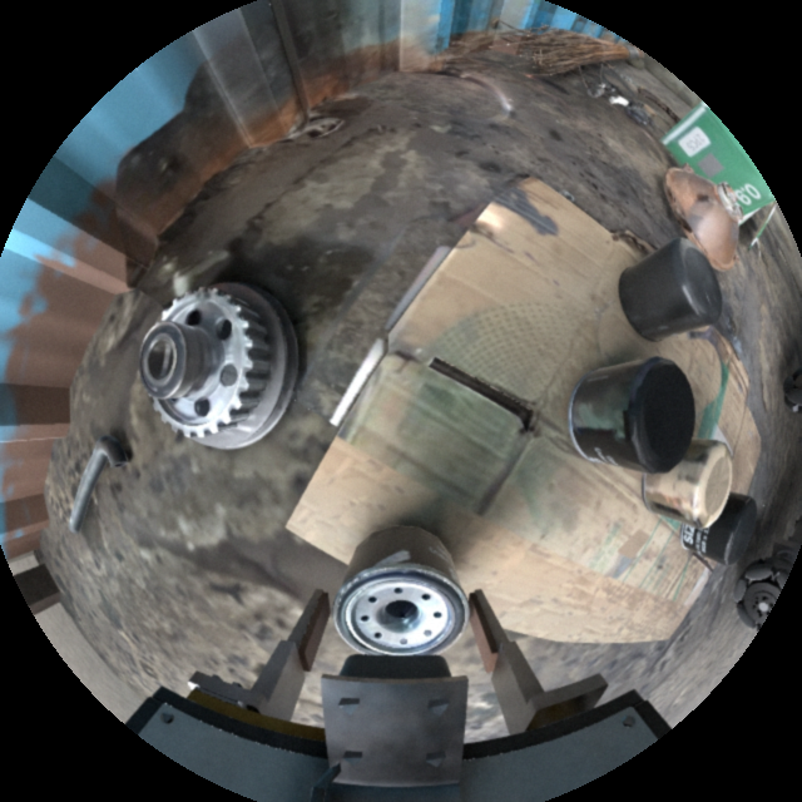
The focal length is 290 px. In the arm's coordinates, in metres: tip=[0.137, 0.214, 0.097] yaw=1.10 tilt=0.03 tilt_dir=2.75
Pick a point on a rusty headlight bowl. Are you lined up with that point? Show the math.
Rusty headlight bowl: pixel (688, 234)
Where the gripper would land: (399, 576)
Offset right in the image ~ 0.314 m
Offset up in the image ~ 0.291 m
Image right, in the arm's axes = (cos(yaw), sin(yaw)) = (cos(1.10), sin(1.10)) = (0.454, 0.891)
Image up, in the arm's axes = (-sin(yaw), cos(yaw)) = (-0.891, 0.454)
Move = offset right * image right + offset up * image up = 0.314 * (0.454, 0.891) + 0.291 * (-0.891, 0.454) = (-0.117, 0.412) m
Goal = tip + move = (0.137, 0.214) + (-0.117, 0.412) = (0.020, 0.626) m
Distance to move = sqrt((-0.117)**2 + 0.412**2) = 0.428 m
Lined up (within 0.02 m)? 0.428 >= 0.02, so no
